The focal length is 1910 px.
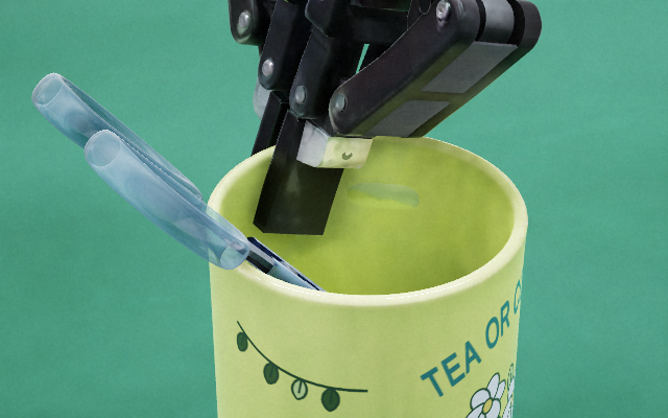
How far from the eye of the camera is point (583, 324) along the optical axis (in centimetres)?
67.9

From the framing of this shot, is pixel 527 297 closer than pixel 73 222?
Yes

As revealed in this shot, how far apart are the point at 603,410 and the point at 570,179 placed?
0.15 m

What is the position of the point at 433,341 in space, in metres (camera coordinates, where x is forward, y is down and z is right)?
(0.486, 0.033, 0.025)

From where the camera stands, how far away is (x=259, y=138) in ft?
1.78

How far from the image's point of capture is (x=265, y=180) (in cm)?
53.7

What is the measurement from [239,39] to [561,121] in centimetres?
28.9

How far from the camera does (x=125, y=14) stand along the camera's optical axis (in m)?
0.89

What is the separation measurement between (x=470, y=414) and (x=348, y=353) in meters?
0.04

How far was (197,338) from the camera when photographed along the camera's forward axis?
26.84 inches

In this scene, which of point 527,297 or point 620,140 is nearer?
point 527,297

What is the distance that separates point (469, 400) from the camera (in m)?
0.50

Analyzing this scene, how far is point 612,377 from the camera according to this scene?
25.73 inches

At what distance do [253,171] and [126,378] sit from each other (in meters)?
0.15

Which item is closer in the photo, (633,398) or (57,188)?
(633,398)

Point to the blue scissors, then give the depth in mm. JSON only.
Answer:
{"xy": [112, 151], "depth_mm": 429}

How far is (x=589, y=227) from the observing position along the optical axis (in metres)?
0.74

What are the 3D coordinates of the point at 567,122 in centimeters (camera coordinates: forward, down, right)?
(80.8, -3.6, 9.8)
